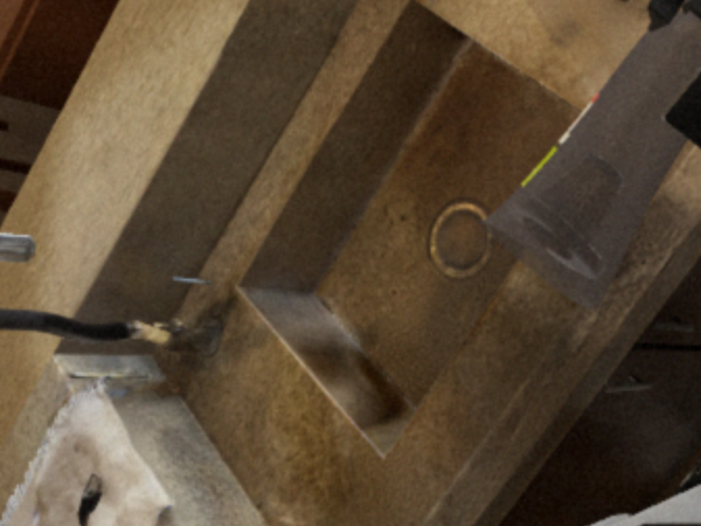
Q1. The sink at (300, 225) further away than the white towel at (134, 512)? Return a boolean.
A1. true

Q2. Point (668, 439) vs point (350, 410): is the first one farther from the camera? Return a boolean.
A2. true

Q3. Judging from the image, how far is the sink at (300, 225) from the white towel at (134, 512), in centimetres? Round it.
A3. 39

